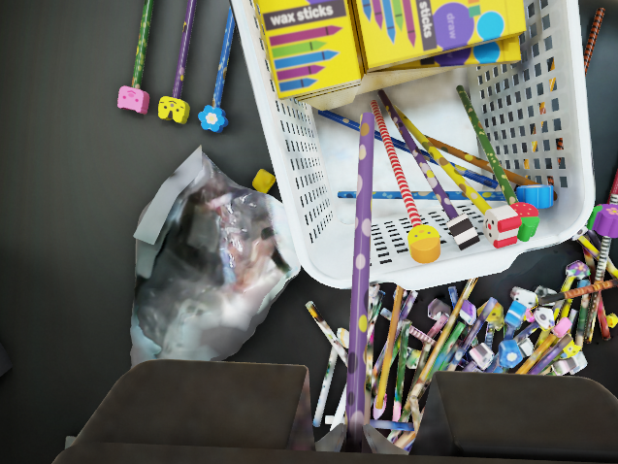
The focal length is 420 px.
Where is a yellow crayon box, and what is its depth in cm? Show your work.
Location: (326, 38)
Edges: (268, 50), (352, 32)
Span in pixels = √((352 − 268)² + (50 − 32)²) = 86 px
Actual span ≈ 5.1 cm
Distance from the camera = focal length × actual span / span in pixels = 420 × 5.1 / 86 = 24.9 cm
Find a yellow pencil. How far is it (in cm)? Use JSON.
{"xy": [503, 231], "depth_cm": 25.7}
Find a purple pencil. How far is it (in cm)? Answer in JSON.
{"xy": [365, 144], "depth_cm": 19.3}
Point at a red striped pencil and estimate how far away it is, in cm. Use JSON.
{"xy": [430, 250], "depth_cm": 25.8}
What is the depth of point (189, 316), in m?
0.391
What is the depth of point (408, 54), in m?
0.259
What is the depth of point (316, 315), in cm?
41.4
